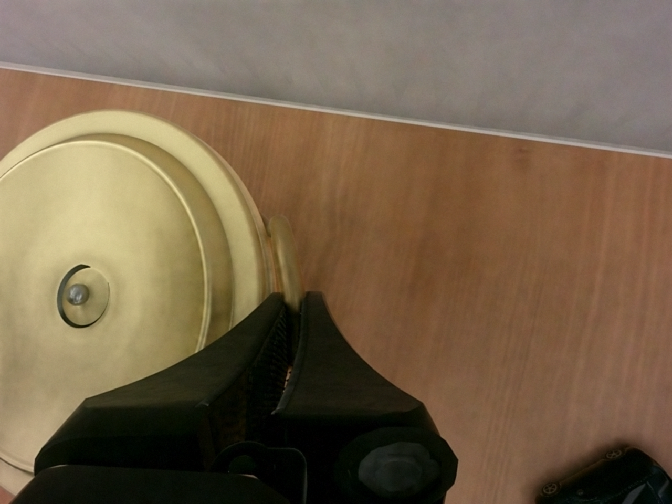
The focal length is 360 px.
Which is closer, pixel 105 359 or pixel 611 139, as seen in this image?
pixel 105 359

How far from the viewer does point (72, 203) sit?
0.159m

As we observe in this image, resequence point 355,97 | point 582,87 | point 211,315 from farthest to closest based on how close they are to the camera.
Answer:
point 355,97, point 582,87, point 211,315

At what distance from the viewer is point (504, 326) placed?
221mm

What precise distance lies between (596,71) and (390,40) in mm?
95

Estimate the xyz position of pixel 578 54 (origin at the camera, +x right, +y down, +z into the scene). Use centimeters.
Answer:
(10.6, -8.6, 15.8)

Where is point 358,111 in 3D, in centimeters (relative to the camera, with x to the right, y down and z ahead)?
(1.6, -10.0, 25.8)

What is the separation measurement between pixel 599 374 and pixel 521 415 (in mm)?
50

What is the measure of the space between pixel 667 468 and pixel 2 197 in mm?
359

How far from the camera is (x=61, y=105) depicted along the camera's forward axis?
1.036 ft

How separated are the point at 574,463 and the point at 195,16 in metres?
0.327

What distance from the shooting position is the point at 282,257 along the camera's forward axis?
0.108 metres

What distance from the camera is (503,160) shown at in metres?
0.233

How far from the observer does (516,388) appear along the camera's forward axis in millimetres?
215

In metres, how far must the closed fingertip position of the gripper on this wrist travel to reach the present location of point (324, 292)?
0.126

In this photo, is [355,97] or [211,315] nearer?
[211,315]

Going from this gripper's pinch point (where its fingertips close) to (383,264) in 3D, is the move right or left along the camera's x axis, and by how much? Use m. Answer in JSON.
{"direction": "right", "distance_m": 0.044}

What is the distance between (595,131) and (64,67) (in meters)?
0.413

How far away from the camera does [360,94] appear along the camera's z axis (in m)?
0.235

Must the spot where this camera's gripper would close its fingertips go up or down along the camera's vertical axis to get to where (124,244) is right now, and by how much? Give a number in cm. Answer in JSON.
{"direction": "up", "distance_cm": 2.3}

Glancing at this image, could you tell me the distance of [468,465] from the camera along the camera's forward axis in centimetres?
21.6

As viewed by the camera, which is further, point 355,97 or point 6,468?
point 355,97

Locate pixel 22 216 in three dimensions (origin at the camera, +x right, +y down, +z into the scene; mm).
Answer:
(-141, -16, 162)

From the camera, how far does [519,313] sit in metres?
0.220

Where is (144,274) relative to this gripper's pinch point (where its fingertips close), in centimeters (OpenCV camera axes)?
(-6.6, -1.1, 2.7)

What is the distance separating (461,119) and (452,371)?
0.161 meters

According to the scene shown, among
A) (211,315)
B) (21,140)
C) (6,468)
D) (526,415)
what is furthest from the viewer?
(21,140)
